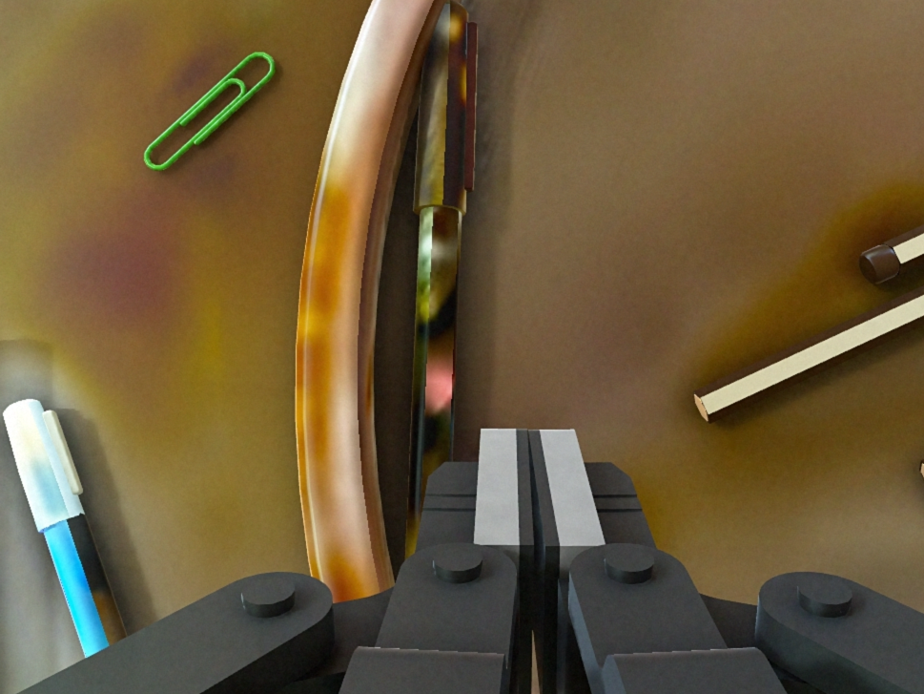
- The surface at (803, 494) is how far from the camera?
- Roughly 21.1 cm.
- tool tip to the striped pencil at (923, 301), distance please
- Roughly 11.7 cm.
- Does the green paper clip at (204, 134) lie on the left-hand or right-hand side of the gripper?
- Left.
- How distant is the blue pen at (101, 628) from the gripper fingertips?
- Roughly 12.9 cm.
- How far left/right, up/down and in/out from the fingertips is the dark pen at (439, 273)?
- Left: 1.6 cm, up: 1.6 cm, forward: 7.9 cm.
- Measure the sideways offset of the surface at (803, 494) from the jaws.
- Right: 6.2 cm.
- To get the tool pointing straight at the surface at (313, 223), which way do I go and by how much?
- Left: 4.2 cm, up: 2.7 cm.
- What is the full left/right, up/down, forward/back move of the jaws toward the surface at (15, 282)?
- Left: 12.3 cm, up: 0.7 cm, forward: 11.1 cm.
